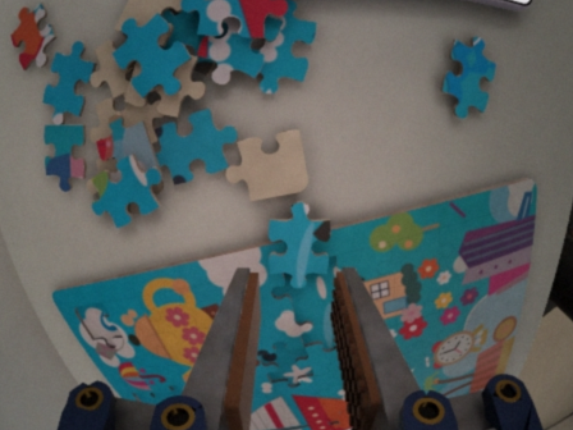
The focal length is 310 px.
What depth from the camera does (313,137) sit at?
132mm

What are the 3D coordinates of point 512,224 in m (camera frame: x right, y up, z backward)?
(0.127, -0.005, -0.143)

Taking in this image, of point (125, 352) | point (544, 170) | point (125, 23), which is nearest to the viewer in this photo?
point (125, 23)

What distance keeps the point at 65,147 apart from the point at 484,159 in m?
0.213

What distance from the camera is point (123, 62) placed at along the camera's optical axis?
11.1 cm

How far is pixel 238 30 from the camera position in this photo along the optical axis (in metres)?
0.111

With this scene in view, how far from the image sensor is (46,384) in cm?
15.7

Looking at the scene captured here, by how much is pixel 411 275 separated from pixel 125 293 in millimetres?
155

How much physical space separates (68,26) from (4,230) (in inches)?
5.30

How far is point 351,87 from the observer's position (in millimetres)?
125

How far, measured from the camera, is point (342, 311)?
0.083m

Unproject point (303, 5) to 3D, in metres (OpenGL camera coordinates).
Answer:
(0.007, 0.090, -0.112)

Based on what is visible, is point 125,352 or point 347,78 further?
point 125,352

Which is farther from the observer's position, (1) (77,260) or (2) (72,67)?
(1) (77,260)

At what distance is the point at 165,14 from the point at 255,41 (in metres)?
0.042

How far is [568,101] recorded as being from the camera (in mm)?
123

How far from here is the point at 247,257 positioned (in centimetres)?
14.6

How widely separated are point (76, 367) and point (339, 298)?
22.7cm

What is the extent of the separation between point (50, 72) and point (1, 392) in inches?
7.65

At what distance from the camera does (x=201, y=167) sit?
0.445ft

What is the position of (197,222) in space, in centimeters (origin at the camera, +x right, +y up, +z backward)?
(-4.3, -0.3, -14.5)

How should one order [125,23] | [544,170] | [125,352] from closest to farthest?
[125,23] → [544,170] → [125,352]

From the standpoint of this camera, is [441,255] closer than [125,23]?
No
